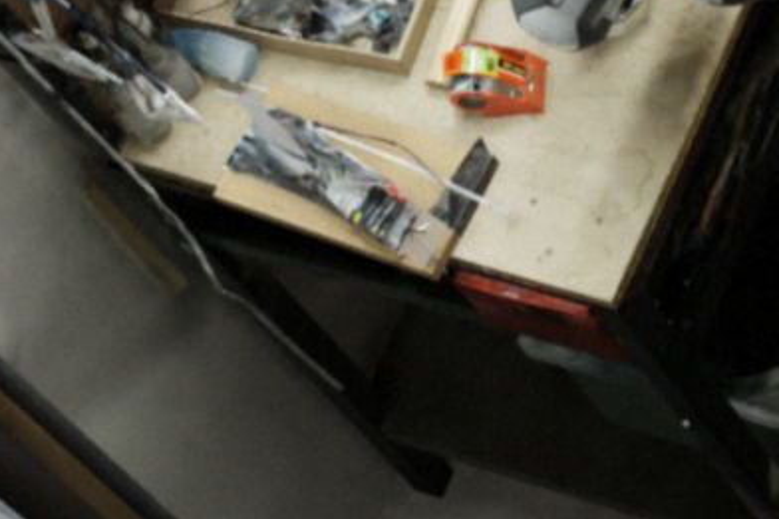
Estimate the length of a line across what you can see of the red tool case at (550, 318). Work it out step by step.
Real size ≈ 16.4 cm
Edge pixels: (461, 293), (613, 336)
Apparent size = sqrt((613 - 461)^2 + (336 - 293)^2) = 158 px
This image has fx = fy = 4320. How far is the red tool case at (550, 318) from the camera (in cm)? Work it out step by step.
Depth = focal length * real size / apparent size = 4320 * 16.4 / 158 = 448.4 cm
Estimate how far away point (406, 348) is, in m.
5.12
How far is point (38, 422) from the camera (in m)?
4.72
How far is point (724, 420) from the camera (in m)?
4.49
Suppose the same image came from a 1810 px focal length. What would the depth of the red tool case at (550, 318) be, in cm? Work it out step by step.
Depth = focal length * real size / apparent size = 1810 * 16.4 / 158 = 187.9 cm
